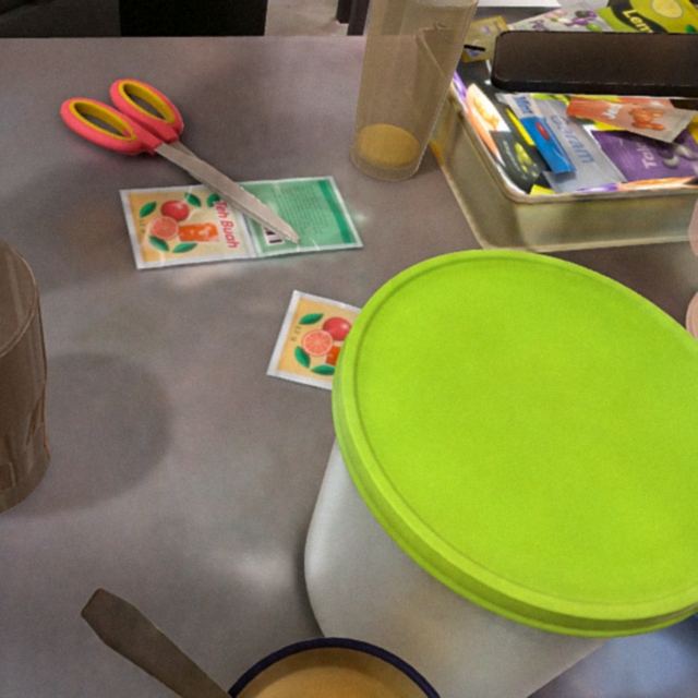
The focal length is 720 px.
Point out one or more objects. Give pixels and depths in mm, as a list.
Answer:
- black phone (621, 56): 542 mm
- pink handled scissors (154, 142): 494 mm
- tall cup (398, 49): 448 mm
- spoon (121, 632): 188 mm
- sachet (328, 212): 490 mm

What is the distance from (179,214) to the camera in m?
0.461

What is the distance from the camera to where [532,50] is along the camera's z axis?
55.7cm

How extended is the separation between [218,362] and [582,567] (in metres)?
0.247

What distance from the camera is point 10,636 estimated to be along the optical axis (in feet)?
0.969

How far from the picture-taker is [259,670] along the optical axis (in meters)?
0.224

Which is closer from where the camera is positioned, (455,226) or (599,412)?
(599,412)

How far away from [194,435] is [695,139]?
399 millimetres

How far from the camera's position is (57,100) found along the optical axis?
0.521 meters

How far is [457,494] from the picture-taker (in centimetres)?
21.0

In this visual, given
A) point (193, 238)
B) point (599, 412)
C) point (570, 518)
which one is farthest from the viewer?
point (193, 238)

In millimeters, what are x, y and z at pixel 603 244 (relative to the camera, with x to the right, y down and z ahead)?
(185, -76, 525)

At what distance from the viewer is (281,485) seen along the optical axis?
359 millimetres

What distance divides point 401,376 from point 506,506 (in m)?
0.052

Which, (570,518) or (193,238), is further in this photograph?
(193,238)

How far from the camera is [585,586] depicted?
0.199m

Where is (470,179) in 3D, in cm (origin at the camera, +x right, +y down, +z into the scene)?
(8.7, -12.1, 51.6)

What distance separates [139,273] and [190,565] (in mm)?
185
